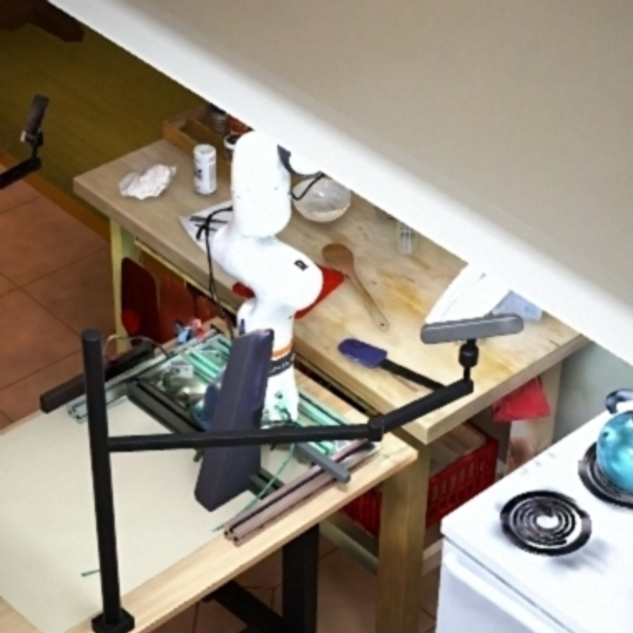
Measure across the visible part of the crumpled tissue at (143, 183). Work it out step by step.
Actual span ≈ 13.1 cm
Edges: (121, 192), (174, 173)
Span in pixels = √((174 − 121)² + (192 − 173)²) = 56 px
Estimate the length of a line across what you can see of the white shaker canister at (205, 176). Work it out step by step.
Actual span ≈ 11.8 cm
Edges: (205, 144), (205, 194)
Span in pixels = 194 − 144 = 50 px
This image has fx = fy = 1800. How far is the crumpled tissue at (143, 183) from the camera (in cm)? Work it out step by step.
Distance from the camera = focal length × actual span / span in pixels = 1800 × 13.1 / 56 = 421.1 cm
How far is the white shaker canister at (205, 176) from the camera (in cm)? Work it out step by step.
Distance from the camera = focal length × actual span / span in pixels = 1800 × 11.8 / 50 = 424.8 cm
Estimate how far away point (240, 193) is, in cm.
333.1
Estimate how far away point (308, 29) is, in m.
1.71
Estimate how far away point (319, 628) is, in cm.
441.4
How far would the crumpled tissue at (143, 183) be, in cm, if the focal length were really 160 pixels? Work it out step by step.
Distance from the camera = focal length × actual span / span in pixels = 160 × 13.1 / 56 = 37.4 cm
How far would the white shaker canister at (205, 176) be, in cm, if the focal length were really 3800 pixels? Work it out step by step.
Distance from the camera = focal length × actual span / span in pixels = 3800 × 11.8 / 50 = 896.8 cm
